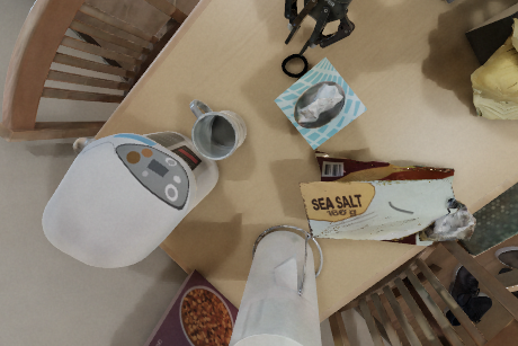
Question: Teleop here, how wide is the grey mug located at (226,132) so I can set the jaws? Use metres. Leave out the unit.
Answer: 0.108

Question: Is the breadth of the tissue box located at (329,108) smaller than 0.06 m?
Answer: No

Question: Need to know the nearer one: the grey mug located at (226,132) or the white water boiler located at (127,222).
Answer: white water boiler

Question: Give me the direct distance from the grey mug located at (226,132) to the white water boiler located at (127,222). Use metres. Leave out the unit.
Answer: 0.282

